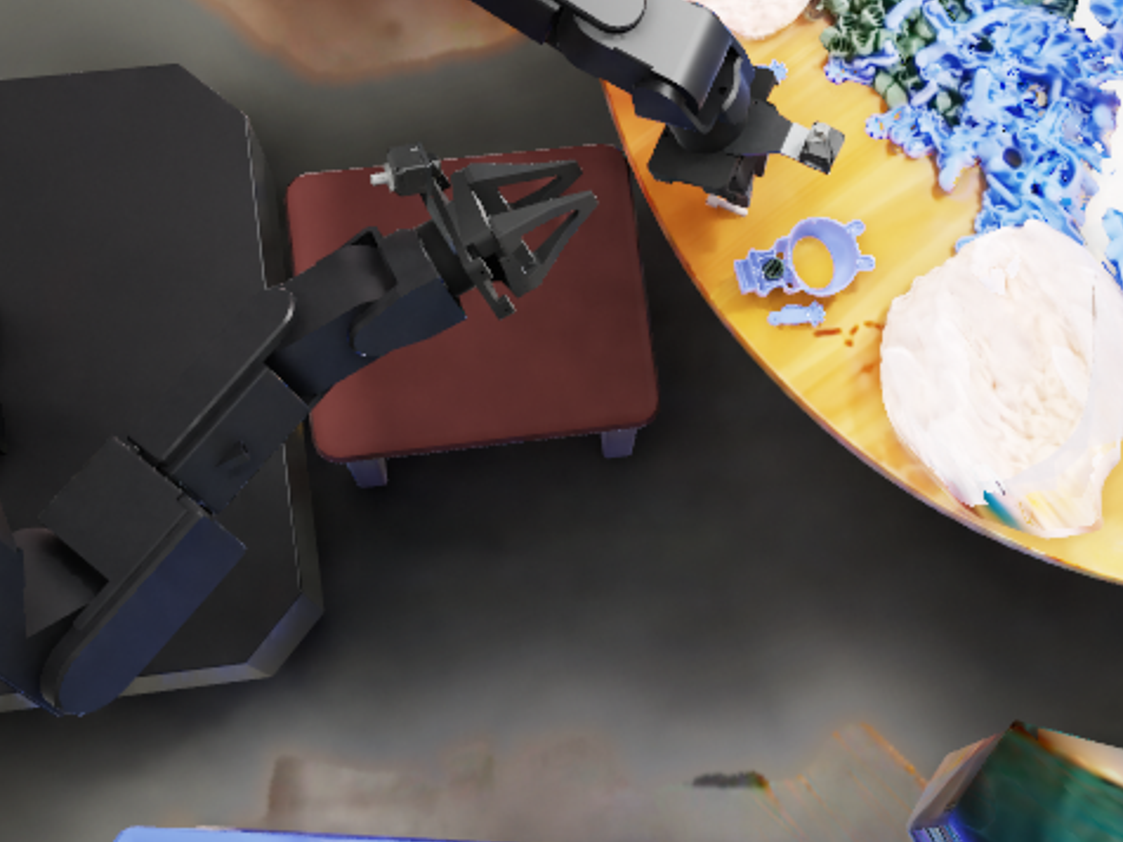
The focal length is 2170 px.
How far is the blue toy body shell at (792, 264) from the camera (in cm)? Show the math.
Actual size ≈ 10.0 cm
Edges: (738, 281), (858, 244)
Apparent size = √((858 − 738)² + (281 − 244)²) = 126 px
Distance from the camera = focal length × actual size ÷ apparent size = 2170 × 10.0 ÷ 126 = 172.2 cm
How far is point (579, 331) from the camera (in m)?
2.126
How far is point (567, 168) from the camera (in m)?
1.551
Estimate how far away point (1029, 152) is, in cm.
171.8
